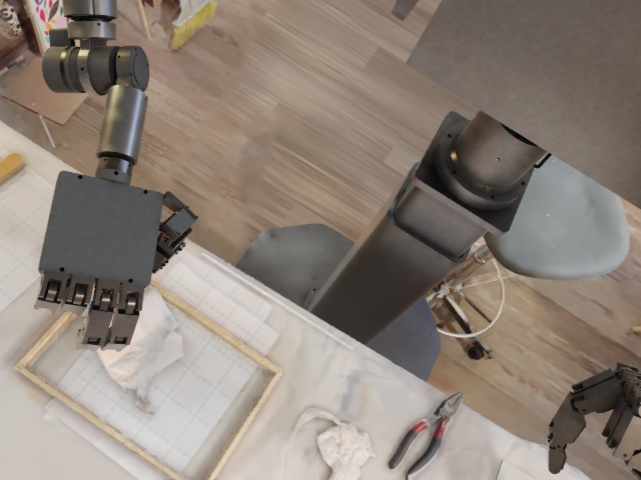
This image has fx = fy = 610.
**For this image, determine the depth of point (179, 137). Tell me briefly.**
Point (179, 137) sits about 2.15 m away.

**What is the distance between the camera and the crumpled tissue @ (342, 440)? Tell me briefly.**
Close to 0.91 m.

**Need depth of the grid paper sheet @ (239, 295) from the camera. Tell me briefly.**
0.98 m.

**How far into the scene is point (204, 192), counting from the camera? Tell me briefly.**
That's 2.08 m.

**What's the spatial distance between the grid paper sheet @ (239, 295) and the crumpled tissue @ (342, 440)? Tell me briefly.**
0.28 m

